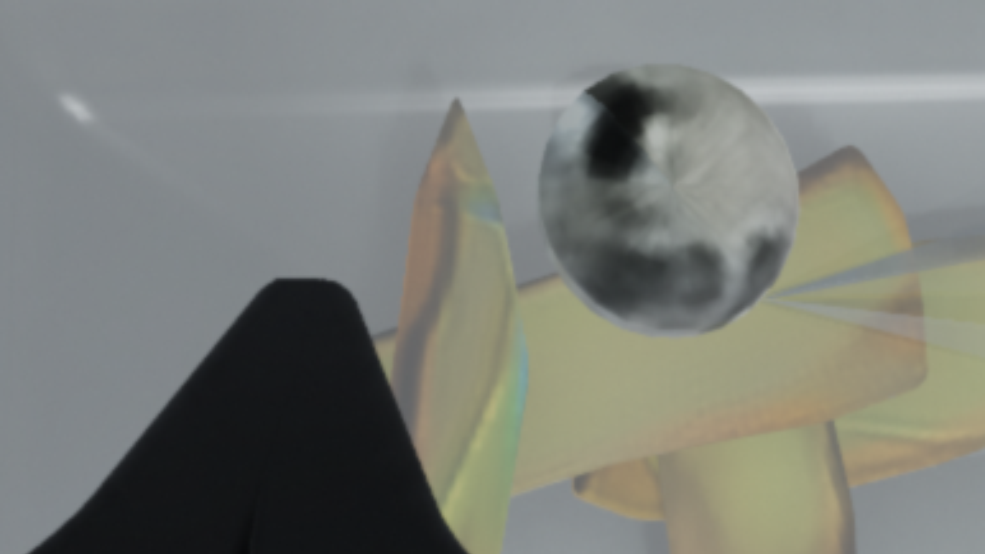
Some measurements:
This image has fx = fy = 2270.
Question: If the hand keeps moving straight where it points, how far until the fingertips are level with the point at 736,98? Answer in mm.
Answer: 36 millimetres.

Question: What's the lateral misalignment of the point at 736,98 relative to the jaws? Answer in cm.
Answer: Right 2.8 centimetres.

